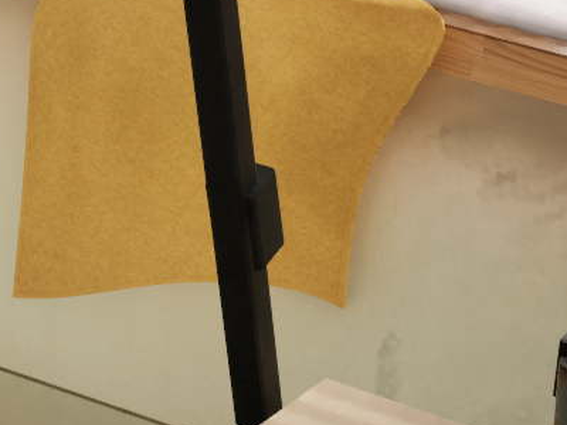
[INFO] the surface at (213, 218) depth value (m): 1.60
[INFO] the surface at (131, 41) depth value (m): 1.82
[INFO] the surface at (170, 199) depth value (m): 1.85
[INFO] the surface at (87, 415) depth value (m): 2.00
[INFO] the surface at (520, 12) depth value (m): 1.74
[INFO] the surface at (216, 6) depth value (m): 1.51
